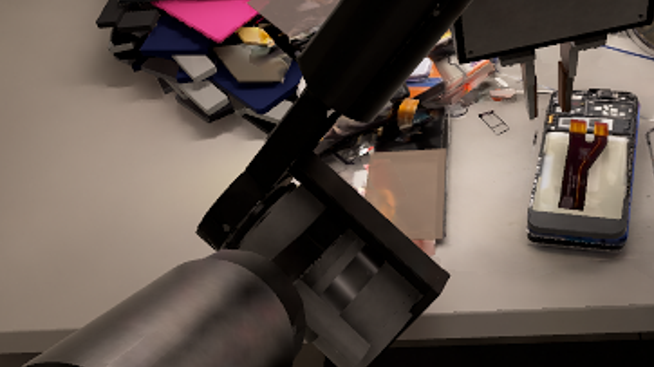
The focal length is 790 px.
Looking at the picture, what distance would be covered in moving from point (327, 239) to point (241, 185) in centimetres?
6.7

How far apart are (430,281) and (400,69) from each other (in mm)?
137

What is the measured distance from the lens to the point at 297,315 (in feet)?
1.361

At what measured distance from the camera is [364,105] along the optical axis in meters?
0.474

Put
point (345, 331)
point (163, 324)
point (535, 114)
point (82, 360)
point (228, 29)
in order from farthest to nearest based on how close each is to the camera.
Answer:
point (228, 29), point (535, 114), point (345, 331), point (163, 324), point (82, 360)

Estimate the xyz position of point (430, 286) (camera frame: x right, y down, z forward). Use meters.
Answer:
(0.066, 0.065, 0.498)

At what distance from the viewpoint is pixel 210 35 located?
80.5 centimetres

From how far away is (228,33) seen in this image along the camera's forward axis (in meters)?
0.802

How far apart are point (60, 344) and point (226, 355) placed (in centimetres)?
6.8

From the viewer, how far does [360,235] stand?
1.657 feet

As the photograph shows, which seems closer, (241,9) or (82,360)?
(82,360)

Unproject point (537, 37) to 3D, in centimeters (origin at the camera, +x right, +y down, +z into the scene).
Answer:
(15.2, -10.6, 56.8)

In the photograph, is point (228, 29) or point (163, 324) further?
point (228, 29)

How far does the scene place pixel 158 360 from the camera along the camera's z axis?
0.301 meters

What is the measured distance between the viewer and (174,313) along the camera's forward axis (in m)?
0.334

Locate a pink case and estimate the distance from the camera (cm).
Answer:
[217,22], 81.6 cm

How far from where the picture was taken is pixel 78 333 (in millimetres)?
315

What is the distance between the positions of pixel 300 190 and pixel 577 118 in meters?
0.294
